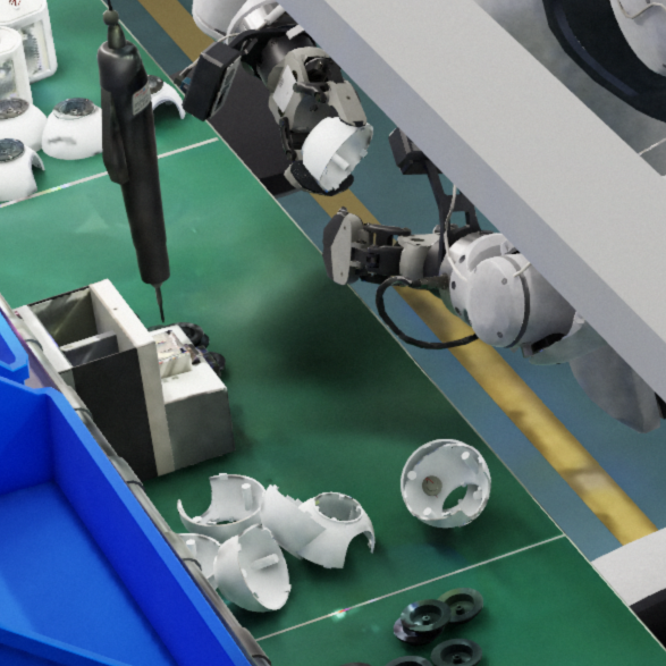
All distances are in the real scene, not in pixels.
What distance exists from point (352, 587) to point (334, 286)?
1.567 feet

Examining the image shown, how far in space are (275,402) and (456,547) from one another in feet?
0.96

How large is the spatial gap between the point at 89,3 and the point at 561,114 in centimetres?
221.2

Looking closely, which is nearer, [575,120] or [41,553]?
[575,120]

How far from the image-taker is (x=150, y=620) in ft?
9.66

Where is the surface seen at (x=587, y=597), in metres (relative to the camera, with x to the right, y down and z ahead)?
(0.209, 0.217, 3.328)

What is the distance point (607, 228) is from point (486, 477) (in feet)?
4.51

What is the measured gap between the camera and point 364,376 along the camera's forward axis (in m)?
3.65

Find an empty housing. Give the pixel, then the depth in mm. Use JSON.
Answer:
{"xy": [439, 463], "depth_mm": 3438}

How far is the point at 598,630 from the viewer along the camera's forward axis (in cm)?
328.9

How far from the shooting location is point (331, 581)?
338.7 cm

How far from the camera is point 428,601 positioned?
3.31 metres

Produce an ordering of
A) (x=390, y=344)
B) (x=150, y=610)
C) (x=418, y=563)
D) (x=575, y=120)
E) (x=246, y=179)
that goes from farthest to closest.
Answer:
1. (x=246, y=179)
2. (x=390, y=344)
3. (x=418, y=563)
4. (x=150, y=610)
5. (x=575, y=120)

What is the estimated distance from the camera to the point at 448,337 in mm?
5282

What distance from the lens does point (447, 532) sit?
3428 mm

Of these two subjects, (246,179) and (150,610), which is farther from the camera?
(246,179)

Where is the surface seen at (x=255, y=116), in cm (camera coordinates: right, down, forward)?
(-8.9, -25.1, 468.7)

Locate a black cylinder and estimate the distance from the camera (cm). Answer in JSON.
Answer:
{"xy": [119, 143], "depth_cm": 352.5}

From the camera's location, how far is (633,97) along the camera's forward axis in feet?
11.53
